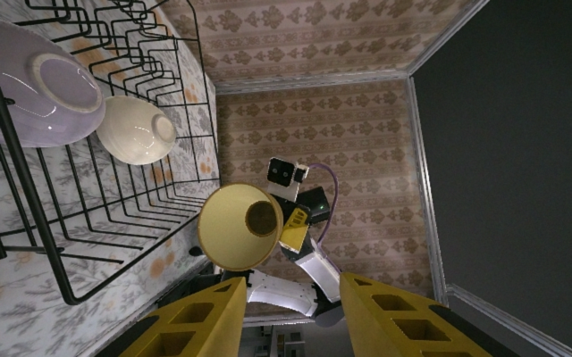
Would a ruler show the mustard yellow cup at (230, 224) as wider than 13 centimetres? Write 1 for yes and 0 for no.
0
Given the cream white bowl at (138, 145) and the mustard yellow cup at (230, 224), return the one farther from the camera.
The cream white bowl
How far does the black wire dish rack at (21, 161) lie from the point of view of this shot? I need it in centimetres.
11.3 centimetres
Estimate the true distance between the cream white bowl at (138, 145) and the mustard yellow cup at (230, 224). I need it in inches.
8.2 inches
